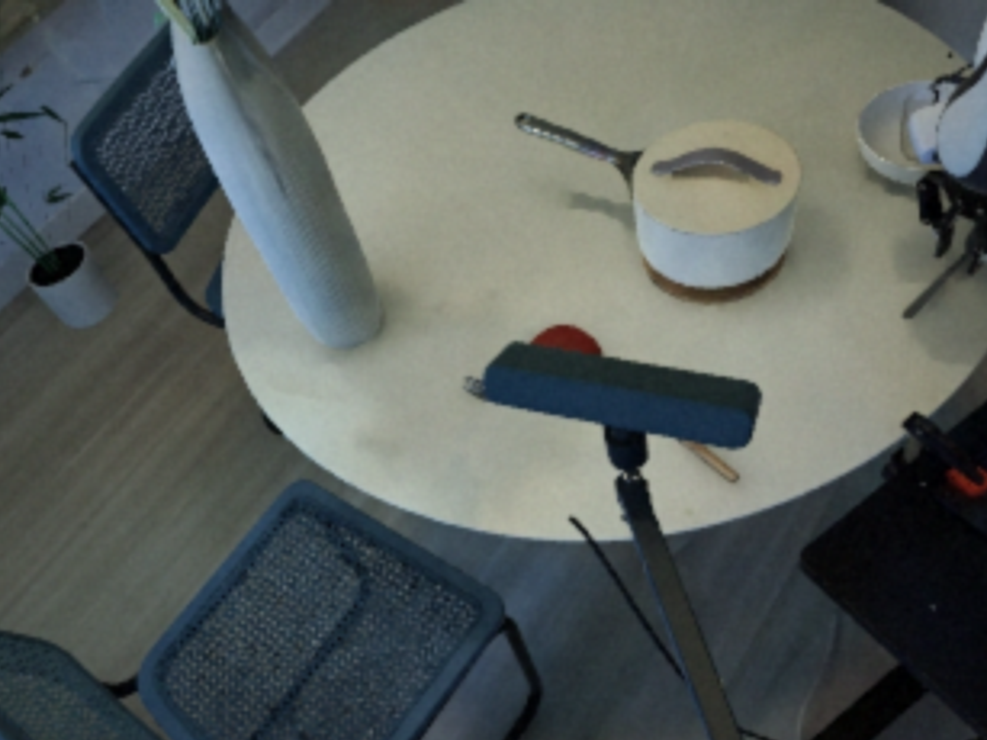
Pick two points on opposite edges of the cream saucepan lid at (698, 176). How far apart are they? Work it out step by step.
Physical span ≈ 20.2 cm
Edges: (633, 176), (803, 176)
Span in pixels = 803 − 633 = 170 px
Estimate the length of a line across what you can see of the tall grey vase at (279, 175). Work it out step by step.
Physical span ≈ 11.2 cm
Edges: (232, 200), (322, 154)
Span in pixels = √((322 − 232)² + (200 − 154)²) = 101 px
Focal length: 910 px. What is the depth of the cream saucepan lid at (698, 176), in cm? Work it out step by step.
Depth = focal length × physical span ÷ span in pixels = 910 × 20.2 ÷ 170 = 108.1 cm
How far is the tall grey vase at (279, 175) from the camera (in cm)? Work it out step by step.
Depth = focal length × physical span ÷ span in pixels = 910 × 11.2 ÷ 101 = 100.9 cm
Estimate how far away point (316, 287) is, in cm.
108.1
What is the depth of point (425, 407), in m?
1.15
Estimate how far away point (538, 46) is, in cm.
150.9
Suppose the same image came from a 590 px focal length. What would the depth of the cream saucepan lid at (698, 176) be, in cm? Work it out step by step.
Depth = focal length × physical span ÷ span in pixels = 590 × 20.2 ÷ 170 = 70.1 cm
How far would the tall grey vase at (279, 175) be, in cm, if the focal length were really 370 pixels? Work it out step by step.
Depth = focal length × physical span ÷ span in pixels = 370 × 11.2 ÷ 101 = 41.0 cm
